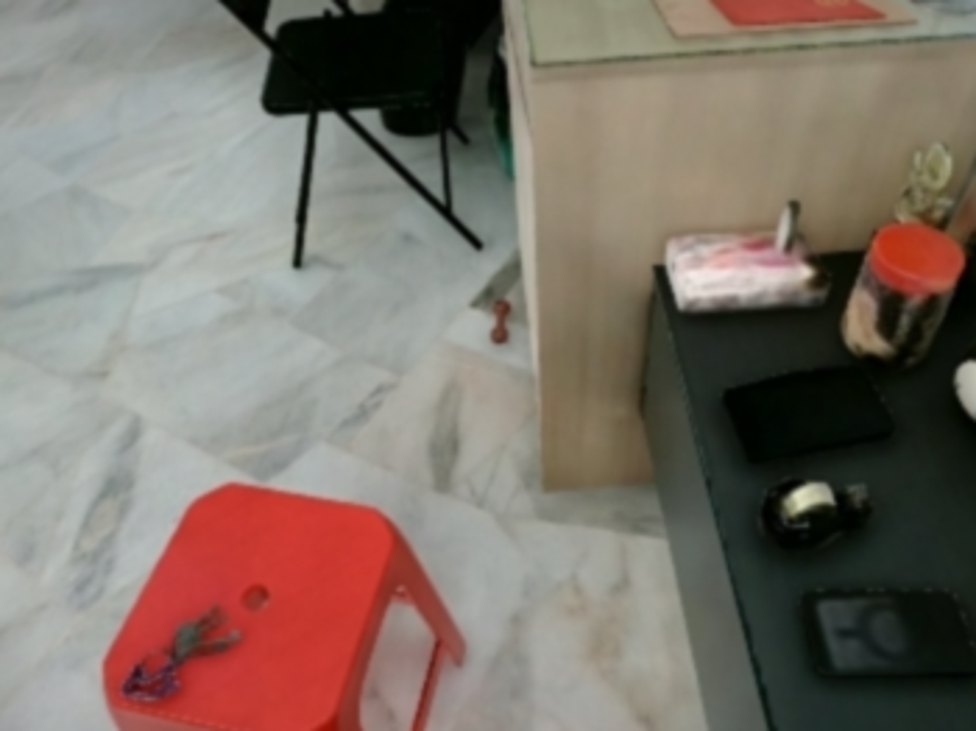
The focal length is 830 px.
Find the real distance, not the image one, between the red plastic stool seen at [324, 553] and the black folding chair seen at [380, 43].
(A) 124.7 cm (B) 198.1 cm (C) 78.5 cm
A
Estimate the physical length of the black pouch seen at [846, 414] from the picture.
(A) 31.4 cm (B) 18.4 cm
B
Next: the black pouch seen at [846, 414] or the black folding chair seen at [380, 43], which is closer to the camera?
(A) the black pouch (B) the black folding chair
A
